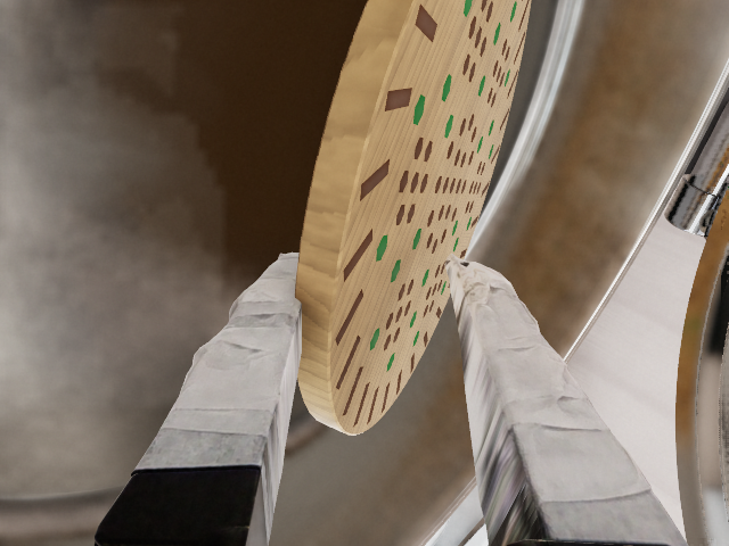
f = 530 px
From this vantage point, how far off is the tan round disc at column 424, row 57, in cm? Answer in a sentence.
From where the picture was taken, the tan round disc at column 424, row 57 is about 10.4 cm away.
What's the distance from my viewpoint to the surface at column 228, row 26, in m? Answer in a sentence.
The camera sees the surface at column 228, row 26 at a depth of 0.127 m.
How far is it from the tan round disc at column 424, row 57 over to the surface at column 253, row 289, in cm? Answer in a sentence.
The segment joining the tan round disc at column 424, row 57 and the surface at column 253, row 289 has a length of 5.7 cm.
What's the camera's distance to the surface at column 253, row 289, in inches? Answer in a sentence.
Along the camera's viewing axis, the surface at column 253, row 289 is 4.2 in out.
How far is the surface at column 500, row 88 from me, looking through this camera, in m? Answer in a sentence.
The distance between the lens and the surface at column 500, row 88 is 0.191 m.
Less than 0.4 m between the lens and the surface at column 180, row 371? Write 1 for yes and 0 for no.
1
